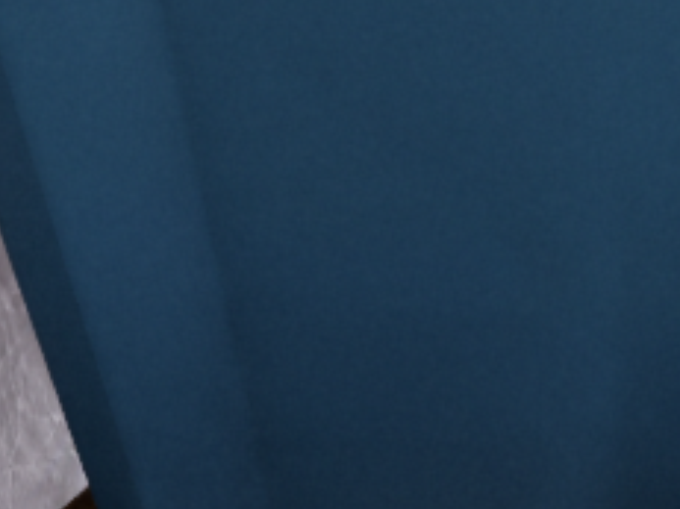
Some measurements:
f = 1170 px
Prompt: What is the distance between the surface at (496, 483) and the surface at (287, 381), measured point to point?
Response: Approximately 16mm

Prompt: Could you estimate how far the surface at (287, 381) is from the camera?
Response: Approximately 76mm

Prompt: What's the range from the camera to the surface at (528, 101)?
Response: Approximately 61mm

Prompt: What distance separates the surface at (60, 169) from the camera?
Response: Approximately 67mm

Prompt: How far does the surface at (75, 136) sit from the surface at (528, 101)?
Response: Approximately 24mm

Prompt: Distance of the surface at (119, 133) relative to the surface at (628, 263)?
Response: Approximately 29mm

